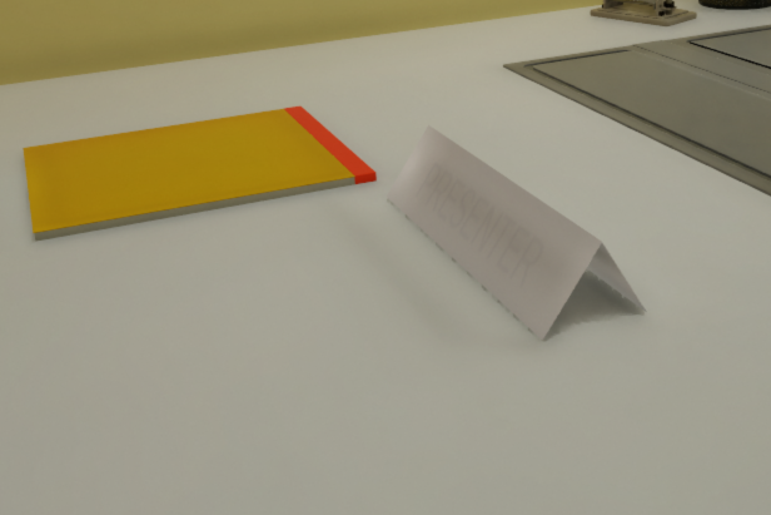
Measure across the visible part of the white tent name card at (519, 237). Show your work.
True size: about 5.4 cm
Endpoints: (479, 281), (549, 205)
Size in pixels = sqrt((549 - 479)^2 + (281 - 205)^2) = 103 px
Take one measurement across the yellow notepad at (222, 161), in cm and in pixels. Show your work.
True size: about 21.0 cm
Endpoints: (28, 194), (341, 142)
Size in pixels = sqrt((341 - 28)^2 + (194 - 142)^2) = 317 px
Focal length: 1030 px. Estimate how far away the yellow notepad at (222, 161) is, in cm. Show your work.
Depth = focal length * true size / size in pixels = 1030 * 21.0 / 317 = 68.2 cm
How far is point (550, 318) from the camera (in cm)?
46.4
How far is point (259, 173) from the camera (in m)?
0.681
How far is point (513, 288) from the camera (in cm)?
49.5
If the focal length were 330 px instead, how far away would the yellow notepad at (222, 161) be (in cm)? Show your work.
Depth = focal length * true size / size in pixels = 330 * 21.0 / 317 = 21.9 cm
